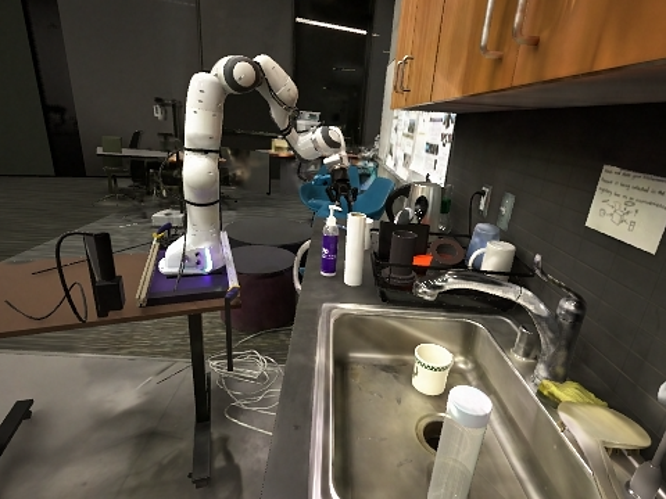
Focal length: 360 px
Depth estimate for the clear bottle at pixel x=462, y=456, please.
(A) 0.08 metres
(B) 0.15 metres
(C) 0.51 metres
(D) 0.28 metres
C
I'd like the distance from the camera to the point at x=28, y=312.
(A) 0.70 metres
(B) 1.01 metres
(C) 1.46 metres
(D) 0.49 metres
B
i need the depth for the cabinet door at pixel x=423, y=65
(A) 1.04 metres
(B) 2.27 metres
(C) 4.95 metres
A
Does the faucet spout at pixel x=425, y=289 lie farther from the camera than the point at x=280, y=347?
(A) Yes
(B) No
B
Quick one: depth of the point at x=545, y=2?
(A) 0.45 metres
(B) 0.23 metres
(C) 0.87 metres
A
